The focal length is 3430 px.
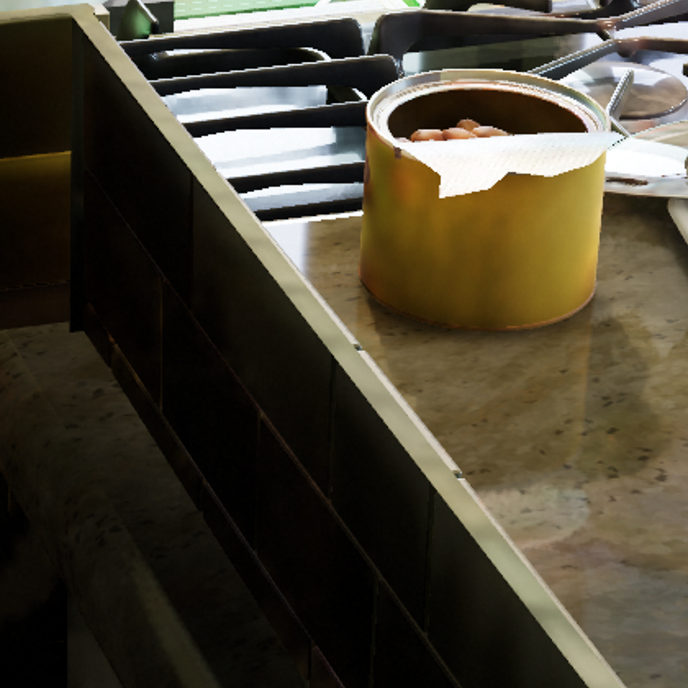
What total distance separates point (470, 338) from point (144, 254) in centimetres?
14.2

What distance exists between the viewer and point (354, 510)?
36.02 inches

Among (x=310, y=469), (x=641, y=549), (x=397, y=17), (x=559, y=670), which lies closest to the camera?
(x=559, y=670)

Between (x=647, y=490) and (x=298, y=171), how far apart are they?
1.640 feet

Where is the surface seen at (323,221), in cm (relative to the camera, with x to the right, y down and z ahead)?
(-0.7, -4.4, 124.7)

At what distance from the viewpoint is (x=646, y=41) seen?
170.6cm

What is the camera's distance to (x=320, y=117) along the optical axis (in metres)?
1.62

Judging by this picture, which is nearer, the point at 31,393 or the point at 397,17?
the point at 31,393

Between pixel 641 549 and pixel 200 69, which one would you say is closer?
pixel 641 549

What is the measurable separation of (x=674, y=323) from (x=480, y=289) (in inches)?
2.84

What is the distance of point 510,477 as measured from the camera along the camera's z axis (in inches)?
42.71

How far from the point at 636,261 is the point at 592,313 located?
47mm

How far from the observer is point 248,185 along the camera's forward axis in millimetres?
1544

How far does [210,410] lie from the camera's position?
1.03 metres

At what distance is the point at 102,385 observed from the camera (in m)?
1.13

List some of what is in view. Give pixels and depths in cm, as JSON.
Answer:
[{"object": "yellow can", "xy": [538, 205], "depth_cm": 115.4}]

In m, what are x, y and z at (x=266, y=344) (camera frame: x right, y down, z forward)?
(-0.022, 0.000, 0.969)

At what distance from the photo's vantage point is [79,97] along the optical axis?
1.12m
